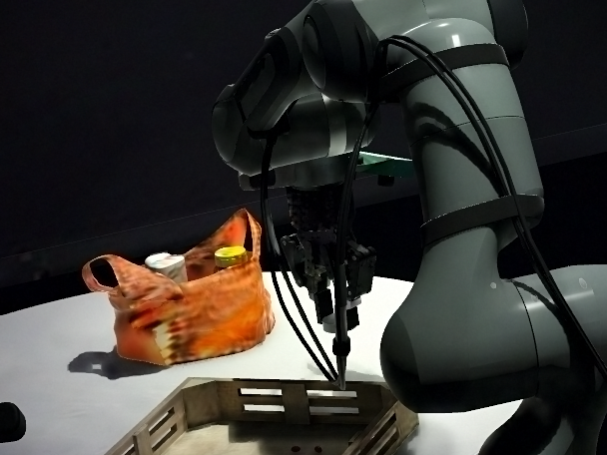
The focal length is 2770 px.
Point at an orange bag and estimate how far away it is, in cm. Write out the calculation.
Pixel: (171, 332)
Endpoints: (113, 323), (262, 273)
Size in the image = √((262 - 113)² + (323 - 273)²) = 157 px
True size ≈ 19.3 cm
Distance = focal length × true size / size in the image = 2770 × 19.3 / 157 = 340.5 cm
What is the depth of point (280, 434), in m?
3.12
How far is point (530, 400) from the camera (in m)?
2.55
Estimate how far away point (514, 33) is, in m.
2.61
